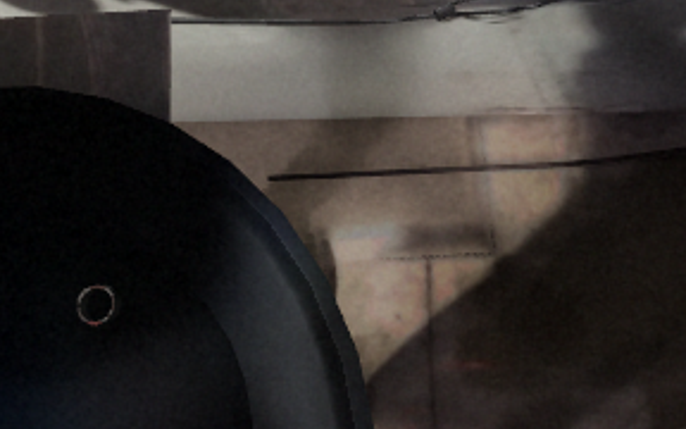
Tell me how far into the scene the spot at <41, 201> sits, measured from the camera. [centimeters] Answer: 17.6
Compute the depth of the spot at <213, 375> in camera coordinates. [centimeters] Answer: 18.0
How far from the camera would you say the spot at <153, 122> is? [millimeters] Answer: 151
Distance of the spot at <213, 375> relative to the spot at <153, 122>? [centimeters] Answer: 7.8
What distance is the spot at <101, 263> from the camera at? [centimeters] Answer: 18.6
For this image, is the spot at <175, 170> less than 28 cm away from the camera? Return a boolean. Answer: True
